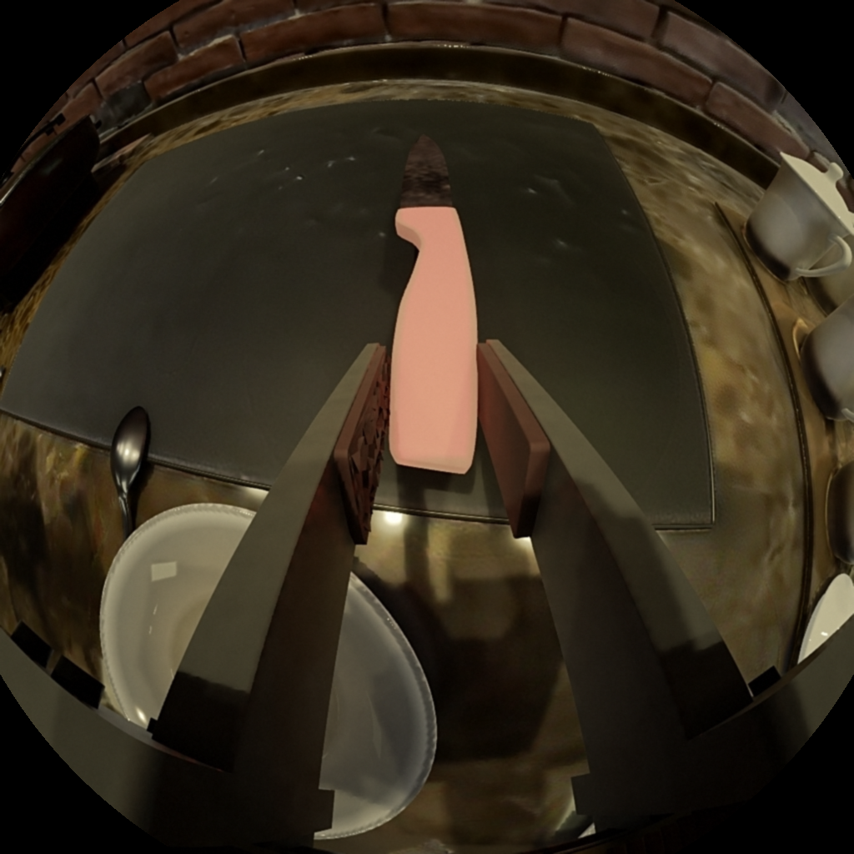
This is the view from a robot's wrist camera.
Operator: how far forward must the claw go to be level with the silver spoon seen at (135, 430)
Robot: 2 centimetres.
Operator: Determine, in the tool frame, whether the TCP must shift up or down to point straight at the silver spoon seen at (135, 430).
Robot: Move the gripper down.
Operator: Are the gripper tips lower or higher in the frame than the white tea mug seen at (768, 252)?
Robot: In the frame, the gripper tips appear lower than the white tea mug seen at (768, 252).
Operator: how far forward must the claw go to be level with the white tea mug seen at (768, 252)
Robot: 12 centimetres.
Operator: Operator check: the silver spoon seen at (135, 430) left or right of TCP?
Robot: Left, no doubt.
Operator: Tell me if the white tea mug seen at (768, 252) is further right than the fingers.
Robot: Yep.
